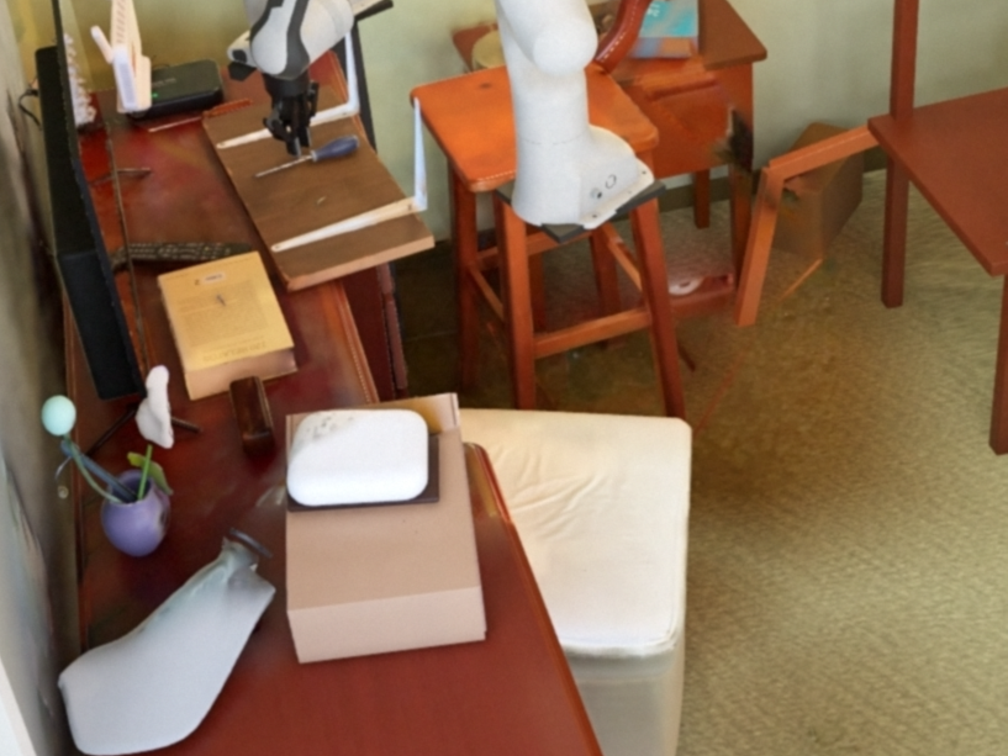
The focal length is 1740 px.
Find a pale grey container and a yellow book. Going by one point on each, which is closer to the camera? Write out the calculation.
Pale grey container: pixel (168, 685), depth ≈ 196.2 cm
Yellow book: pixel (264, 337), depth ≈ 244.4 cm
Depths: 196.2 < 244.4
Answer: pale grey container
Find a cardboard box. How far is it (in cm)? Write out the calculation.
Pixel: (347, 588)
Opposite edges: (286, 539), (471, 516)
Size in the image = √((471 - 286)² + (539 - 516)²) = 186 px
True size ≈ 22.0 cm
Depth = focal length × true size / size in the image = 1740 × 22.0 / 186 = 205.8 cm
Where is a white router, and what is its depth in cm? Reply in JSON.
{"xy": [126, 27], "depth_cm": 297.1}
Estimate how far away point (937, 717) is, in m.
2.776
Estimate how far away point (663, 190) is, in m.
2.683
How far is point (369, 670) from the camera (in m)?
1.996
